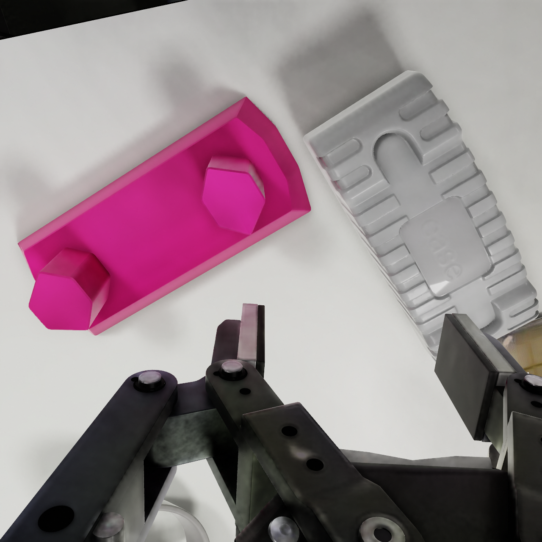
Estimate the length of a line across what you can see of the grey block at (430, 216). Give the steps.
Real size ≈ 13.3 cm
Edge pixels: (361, 98), (500, 337)
Size in the image = sqrt((500 - 361)^2 + (337 - 98)^2) = 276 px
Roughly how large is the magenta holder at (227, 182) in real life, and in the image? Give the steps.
Real size ≈ 13.8 cm
Edge pixels: (30, 297), (288, 148)
Size in the image = sqrt((288 - 30)^2 + (297 - 148)^2) = 298 px
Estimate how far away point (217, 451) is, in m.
0.119
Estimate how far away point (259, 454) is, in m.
0.091
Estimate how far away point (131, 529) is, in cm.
9.4
